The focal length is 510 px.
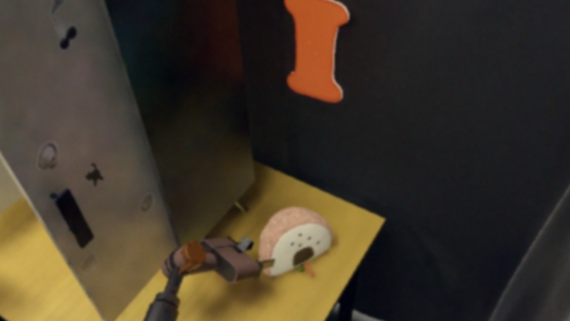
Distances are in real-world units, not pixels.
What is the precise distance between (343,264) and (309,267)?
3.89 inches

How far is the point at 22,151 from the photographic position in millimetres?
803

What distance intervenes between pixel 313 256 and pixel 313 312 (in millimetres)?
161

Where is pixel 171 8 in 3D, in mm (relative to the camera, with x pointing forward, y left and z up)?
(938, 204, 272)

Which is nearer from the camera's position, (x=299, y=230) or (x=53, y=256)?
(x=299, y=230)

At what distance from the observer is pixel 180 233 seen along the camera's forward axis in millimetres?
1262

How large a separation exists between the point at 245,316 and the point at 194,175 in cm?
40.9

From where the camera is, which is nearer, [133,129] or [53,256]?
[133,129]

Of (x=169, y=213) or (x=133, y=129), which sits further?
(x=169, y=213)

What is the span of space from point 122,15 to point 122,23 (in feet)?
0.043

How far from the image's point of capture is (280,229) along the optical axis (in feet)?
4.488

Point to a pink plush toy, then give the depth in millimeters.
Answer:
[309,233], 1389 millimeters

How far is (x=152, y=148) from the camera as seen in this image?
1042mm

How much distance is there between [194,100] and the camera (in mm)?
1103

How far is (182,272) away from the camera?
1.077 meters

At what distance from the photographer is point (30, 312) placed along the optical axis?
136.9 centimetres

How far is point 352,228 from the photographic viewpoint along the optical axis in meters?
1.525

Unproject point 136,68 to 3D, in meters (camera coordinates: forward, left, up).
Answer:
(0.918, 0.262, 0.162)
